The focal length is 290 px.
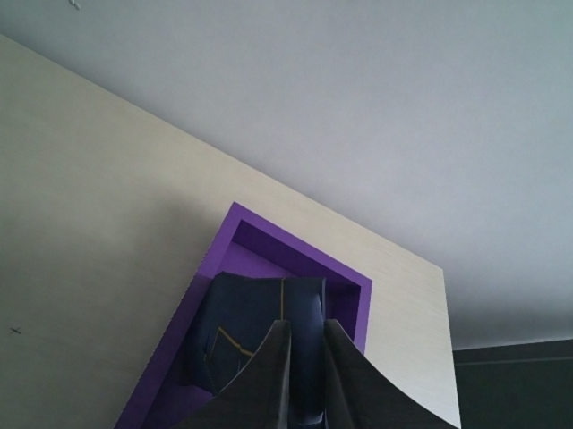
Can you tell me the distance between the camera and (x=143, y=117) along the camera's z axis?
0.531 m

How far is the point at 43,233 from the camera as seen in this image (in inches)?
14.97

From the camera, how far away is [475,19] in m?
0.334

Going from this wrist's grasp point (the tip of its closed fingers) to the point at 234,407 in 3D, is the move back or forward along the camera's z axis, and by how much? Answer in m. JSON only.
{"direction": "back", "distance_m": 0.053}

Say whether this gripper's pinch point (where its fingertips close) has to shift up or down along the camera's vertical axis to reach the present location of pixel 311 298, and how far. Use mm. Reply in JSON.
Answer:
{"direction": "up", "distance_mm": 18}

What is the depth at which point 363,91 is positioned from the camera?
42.8cm

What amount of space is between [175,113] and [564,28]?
21.47 inches

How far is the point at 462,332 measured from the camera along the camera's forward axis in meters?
1.061

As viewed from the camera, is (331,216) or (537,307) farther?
(537,307)

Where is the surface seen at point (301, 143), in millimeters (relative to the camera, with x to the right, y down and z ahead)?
(26, -127, 527)

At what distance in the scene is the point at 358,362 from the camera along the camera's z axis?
0.274 feet

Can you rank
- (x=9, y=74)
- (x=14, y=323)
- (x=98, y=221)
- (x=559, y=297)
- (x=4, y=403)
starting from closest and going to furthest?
(x=4, y=403) → (x=14, y=323) → (x=98, y=221) → (x=9, y=74) → (x=559, y=297)

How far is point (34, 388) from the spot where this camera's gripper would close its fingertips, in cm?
36.7

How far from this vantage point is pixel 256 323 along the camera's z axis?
171 millimetres

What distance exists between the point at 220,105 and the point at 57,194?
27.3cm

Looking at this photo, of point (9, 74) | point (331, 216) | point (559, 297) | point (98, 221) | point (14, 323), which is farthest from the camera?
point (559, 297)

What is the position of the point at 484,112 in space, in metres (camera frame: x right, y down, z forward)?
(0.279, -0.144, 0.415)

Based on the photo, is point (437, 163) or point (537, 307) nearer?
point (437, 163)

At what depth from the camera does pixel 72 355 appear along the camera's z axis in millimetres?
341

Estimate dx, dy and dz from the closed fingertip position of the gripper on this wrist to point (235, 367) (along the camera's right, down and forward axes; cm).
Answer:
(-4.0, 4.6, 6.9)

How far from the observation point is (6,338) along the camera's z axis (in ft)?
1.055

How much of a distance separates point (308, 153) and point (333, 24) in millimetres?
215

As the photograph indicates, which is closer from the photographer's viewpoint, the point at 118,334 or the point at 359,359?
the point at 359,359

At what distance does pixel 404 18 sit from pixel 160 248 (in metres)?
0.442

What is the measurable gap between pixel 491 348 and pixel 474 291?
1.595ft

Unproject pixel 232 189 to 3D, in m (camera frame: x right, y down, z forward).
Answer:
(-0.102, -0.048, 0.553)
